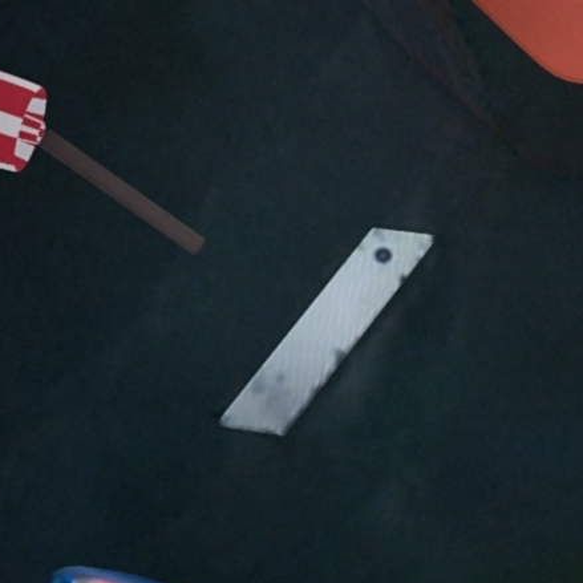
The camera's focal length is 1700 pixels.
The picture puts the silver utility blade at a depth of 510 millimetres.
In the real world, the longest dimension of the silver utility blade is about 79 millimetres.
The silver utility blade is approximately 18 millimetres in width.
